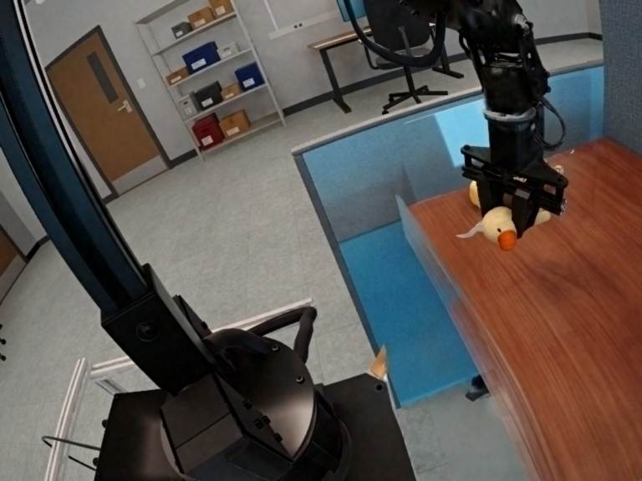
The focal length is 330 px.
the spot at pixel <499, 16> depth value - 0.140 metres
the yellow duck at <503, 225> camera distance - 0.239 metres
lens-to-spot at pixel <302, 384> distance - 0.163 metres
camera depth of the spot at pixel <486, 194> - 0.251 metres
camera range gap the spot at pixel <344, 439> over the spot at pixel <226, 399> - 0.098 metres
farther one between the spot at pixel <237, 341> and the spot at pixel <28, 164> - the spot at pixel <237, 341>
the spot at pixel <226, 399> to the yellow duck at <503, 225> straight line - 0.233 metres
